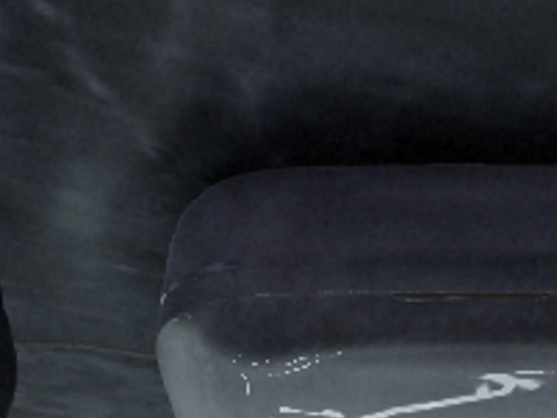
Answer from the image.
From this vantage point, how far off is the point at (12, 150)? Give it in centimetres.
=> Roughly 8.5 cm
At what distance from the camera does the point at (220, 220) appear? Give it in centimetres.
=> Roughly 8.0 cm
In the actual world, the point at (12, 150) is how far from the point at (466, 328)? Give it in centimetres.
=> Roughly 3.9 cm
